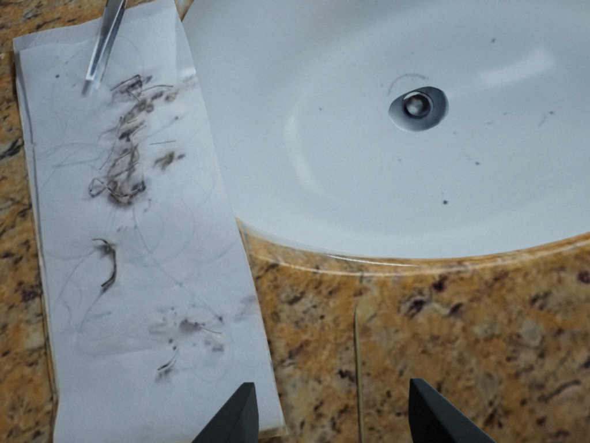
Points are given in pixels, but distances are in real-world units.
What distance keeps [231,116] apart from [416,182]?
162mm

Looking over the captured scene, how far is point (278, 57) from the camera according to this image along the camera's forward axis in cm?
30.3

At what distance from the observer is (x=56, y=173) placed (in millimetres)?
189

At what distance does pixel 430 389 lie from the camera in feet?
0.288

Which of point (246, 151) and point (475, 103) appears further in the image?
point (475, 103)

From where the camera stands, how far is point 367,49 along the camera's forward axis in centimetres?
33.8

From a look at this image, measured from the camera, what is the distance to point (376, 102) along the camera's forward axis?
35.4 centimetres

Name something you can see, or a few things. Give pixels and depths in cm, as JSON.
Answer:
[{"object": "toothpick", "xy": [357, 341], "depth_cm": 16.1}, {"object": "metal tweezers", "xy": [109, 23], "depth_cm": 19.8}]

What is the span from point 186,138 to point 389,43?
9.41 inches

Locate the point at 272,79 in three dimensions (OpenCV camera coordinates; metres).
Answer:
(-0.019, -0.117, 0.310)

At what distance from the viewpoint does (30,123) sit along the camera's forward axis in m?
0.196

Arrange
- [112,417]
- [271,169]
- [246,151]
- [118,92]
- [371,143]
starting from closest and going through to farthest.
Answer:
[112,417]
[118,92]
[246,151]
[271,169]
[371,143]

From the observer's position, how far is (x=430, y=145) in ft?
1.119

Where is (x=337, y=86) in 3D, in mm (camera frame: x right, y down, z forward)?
(38, -122, 340)

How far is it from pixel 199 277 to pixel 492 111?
0.999ft

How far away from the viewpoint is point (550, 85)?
32.3 cm

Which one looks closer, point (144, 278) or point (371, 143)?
point (144, 278)

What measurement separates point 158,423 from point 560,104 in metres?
0.369
